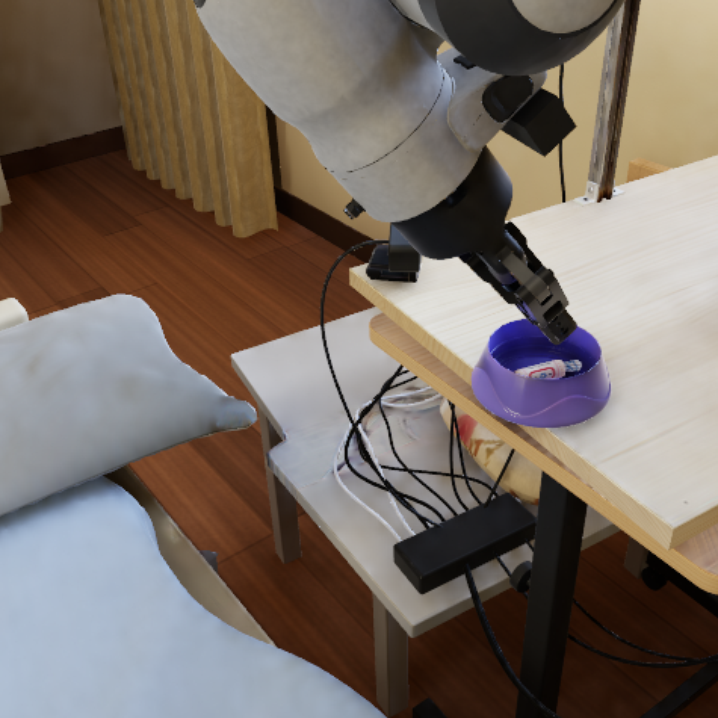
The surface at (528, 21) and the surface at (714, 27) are one hundred ten centimetres apart.
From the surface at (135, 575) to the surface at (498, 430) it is forty-one centimetres.
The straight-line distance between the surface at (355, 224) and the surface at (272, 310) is thirty-five centimetres.
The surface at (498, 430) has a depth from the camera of sixty-six centimetres.
